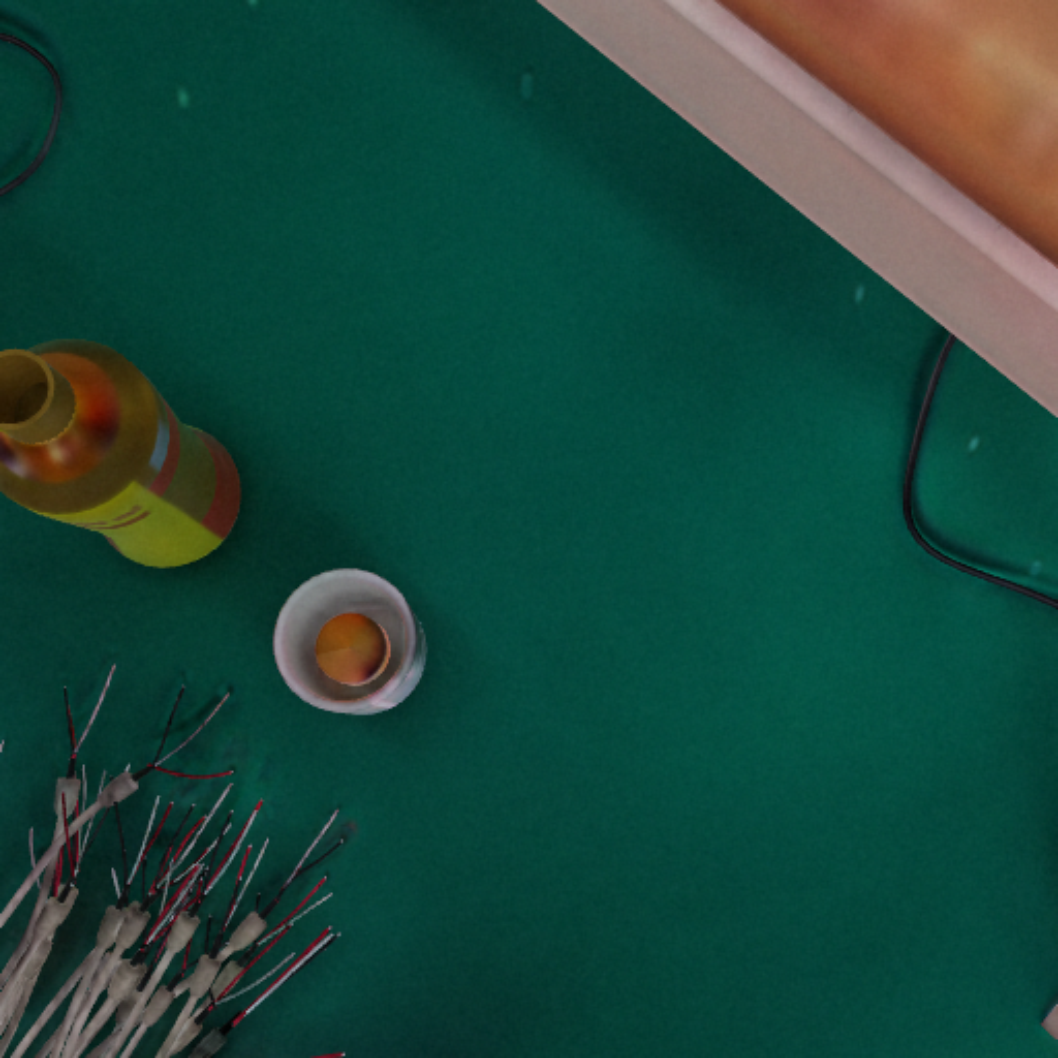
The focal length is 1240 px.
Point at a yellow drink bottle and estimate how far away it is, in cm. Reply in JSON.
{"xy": [98, 428], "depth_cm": 45.7}
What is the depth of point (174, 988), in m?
0.574
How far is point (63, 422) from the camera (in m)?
0.442
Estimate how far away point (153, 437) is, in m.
0.476
